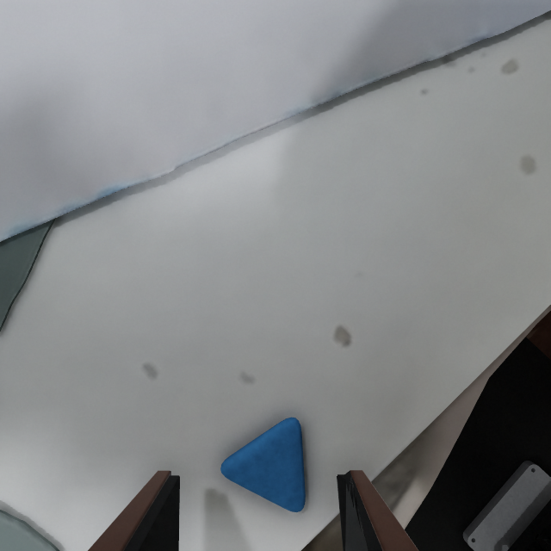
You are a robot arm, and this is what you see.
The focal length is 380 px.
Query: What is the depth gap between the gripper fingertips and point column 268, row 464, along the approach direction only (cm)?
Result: 2.3 centimeters
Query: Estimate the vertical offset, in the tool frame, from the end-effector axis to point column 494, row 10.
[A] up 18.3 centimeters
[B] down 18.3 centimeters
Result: A
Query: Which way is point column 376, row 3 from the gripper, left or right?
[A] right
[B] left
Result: A
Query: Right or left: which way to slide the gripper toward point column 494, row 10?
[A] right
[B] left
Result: A
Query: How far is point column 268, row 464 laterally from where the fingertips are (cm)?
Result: right 0.2 centimeters
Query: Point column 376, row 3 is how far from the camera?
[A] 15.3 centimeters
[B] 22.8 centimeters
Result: A
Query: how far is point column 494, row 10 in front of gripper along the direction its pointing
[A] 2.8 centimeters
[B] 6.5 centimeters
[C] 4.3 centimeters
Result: A
